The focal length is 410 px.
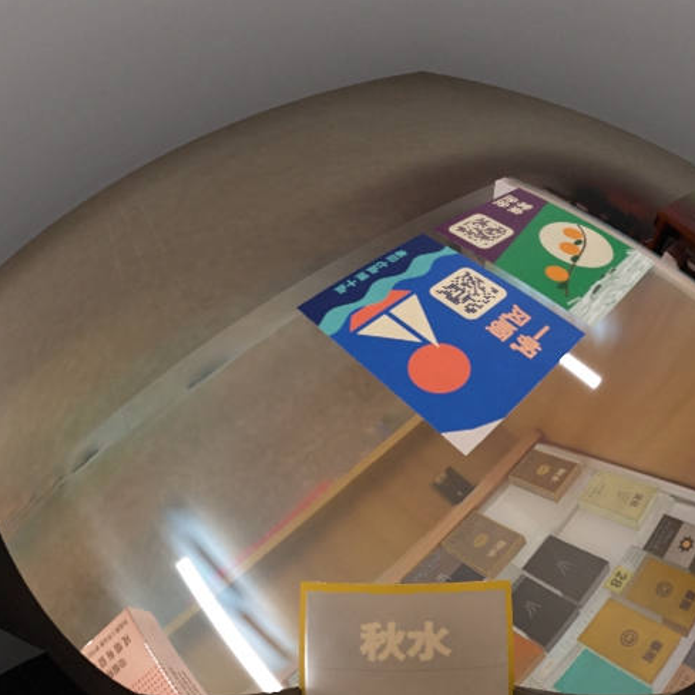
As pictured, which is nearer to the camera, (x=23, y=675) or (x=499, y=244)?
(x=23, y=675)

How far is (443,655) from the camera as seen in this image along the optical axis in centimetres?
8.9

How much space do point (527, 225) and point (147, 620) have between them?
1.204ft

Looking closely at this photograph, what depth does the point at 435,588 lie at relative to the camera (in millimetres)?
102

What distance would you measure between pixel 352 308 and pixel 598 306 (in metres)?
0.165

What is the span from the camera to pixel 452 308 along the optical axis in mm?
248

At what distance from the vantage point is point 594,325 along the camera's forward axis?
226mm

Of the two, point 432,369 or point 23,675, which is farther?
point 432,369

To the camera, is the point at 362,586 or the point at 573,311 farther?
the point at 573,311

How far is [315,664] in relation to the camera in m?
0.092

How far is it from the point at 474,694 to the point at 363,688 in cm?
3.2

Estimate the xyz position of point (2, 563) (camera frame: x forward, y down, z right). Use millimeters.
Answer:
(23, 16, -32)

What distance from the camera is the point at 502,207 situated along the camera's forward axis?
32.6cm

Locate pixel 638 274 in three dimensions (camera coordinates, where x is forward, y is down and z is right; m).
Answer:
(0.256, -0.067, 0.220)

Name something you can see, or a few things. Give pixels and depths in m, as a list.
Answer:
- green qr code sign (506, 230): 0.302 m
- blue qr code sign (464, 349): 0.225 m

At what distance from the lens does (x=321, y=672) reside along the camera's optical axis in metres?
0.090

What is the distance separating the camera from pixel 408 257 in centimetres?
28.8

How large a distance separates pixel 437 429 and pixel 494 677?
0.124m
